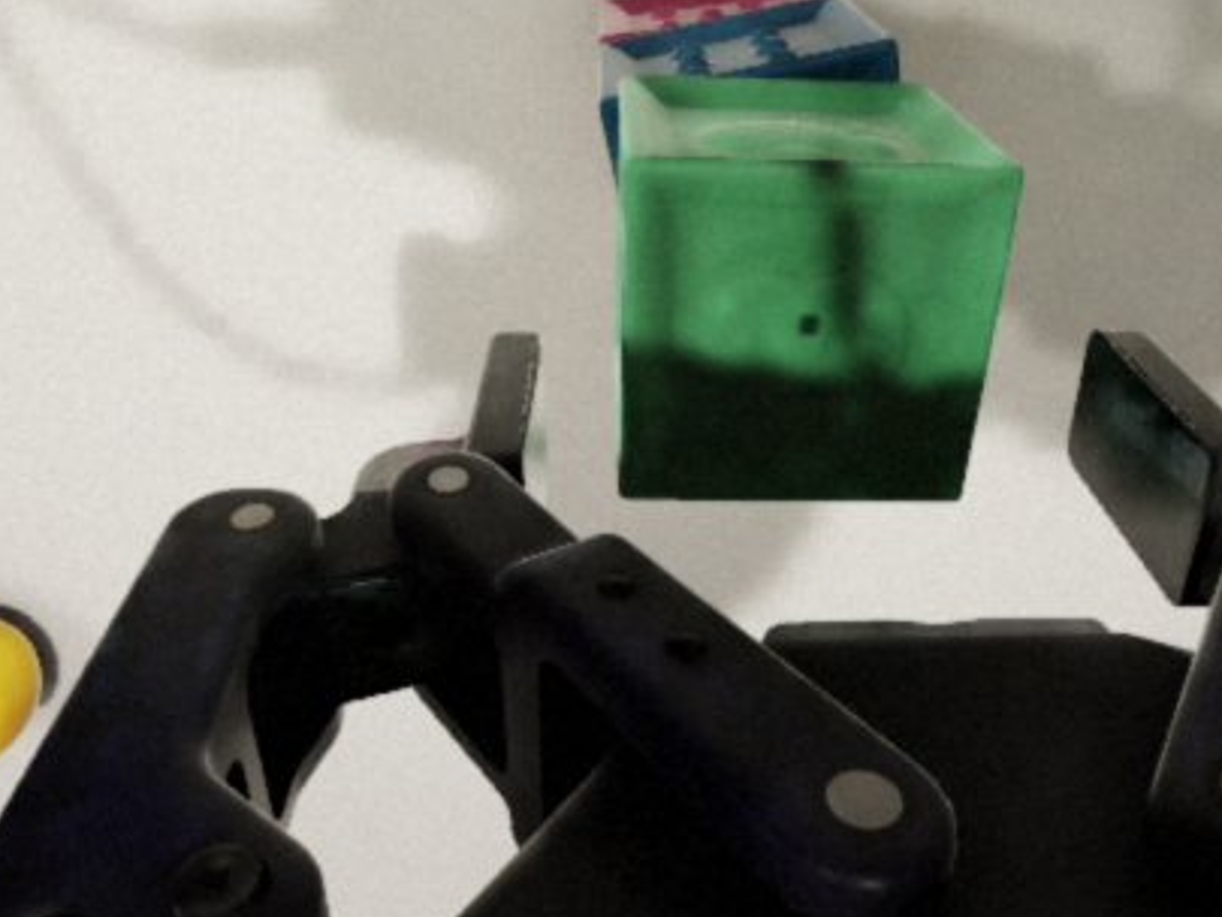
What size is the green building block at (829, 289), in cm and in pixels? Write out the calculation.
True size ≈ 5.4 cm
Endpoints: (615, 287), (1001, 291)
Apparent size = √((1001 − 615)² + (291 − 287)²) = 386 px
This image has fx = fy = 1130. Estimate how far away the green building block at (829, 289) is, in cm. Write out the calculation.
Distance from the camera = focal length × true size ÷ apparent size = 1130 × 5.4 ÷ 386 = 15.8 cm
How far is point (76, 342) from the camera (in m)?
0.333
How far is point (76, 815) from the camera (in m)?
0.076
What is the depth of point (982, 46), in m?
0.301
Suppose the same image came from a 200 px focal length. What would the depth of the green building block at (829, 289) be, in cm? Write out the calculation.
Distance from the camera = focal length × true size ÷ apparent size = 200 × 5.4 ÷ 386 = 2.8 cm
